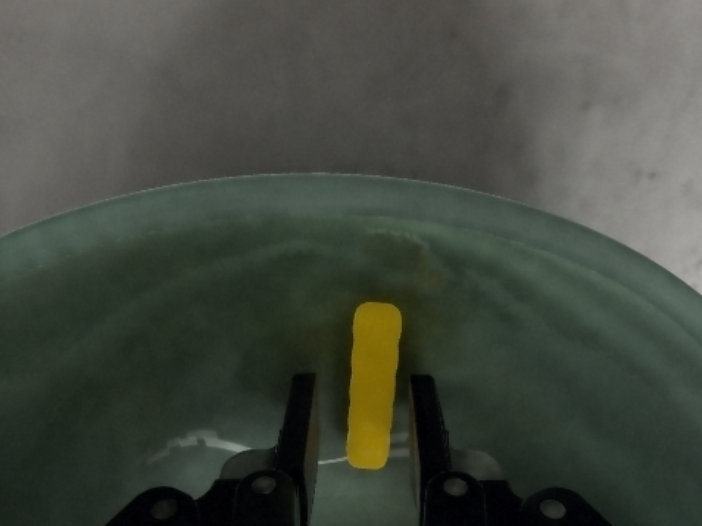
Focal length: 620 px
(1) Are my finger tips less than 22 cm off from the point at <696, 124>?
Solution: yep
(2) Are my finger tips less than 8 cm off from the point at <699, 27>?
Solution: nope
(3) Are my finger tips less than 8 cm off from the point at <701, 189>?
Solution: nope
